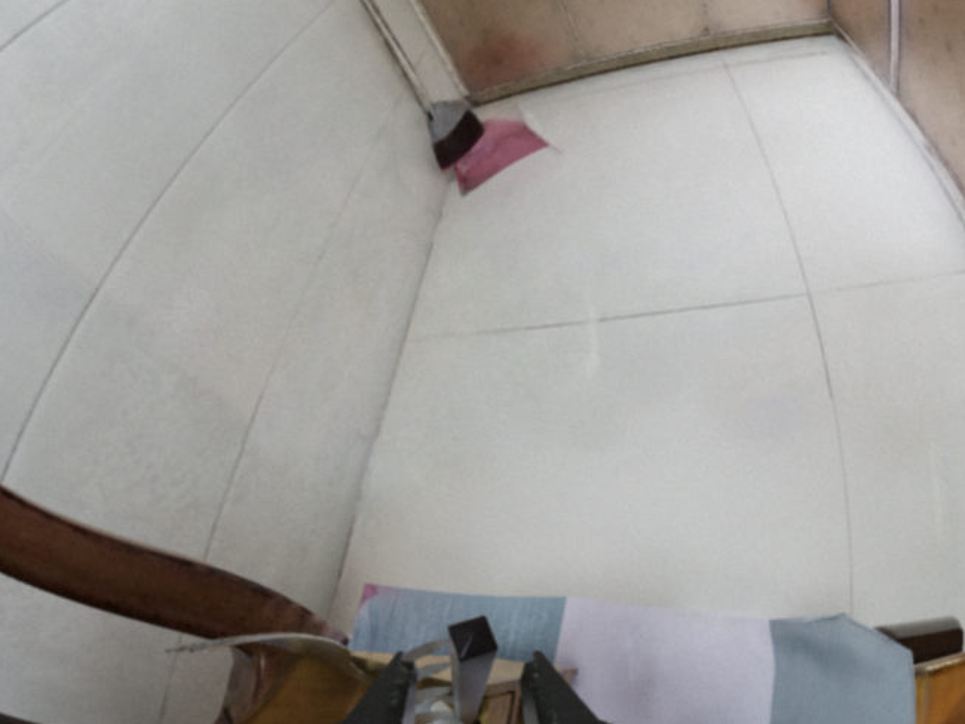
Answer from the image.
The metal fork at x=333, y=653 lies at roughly 15 cm from the camera.
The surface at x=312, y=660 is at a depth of 15 cm.
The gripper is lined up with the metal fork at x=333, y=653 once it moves 5 cm to the left and 5 cm down.
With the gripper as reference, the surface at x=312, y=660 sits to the left.
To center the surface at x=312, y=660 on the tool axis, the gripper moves 6 cm to the left and 6 cm down.
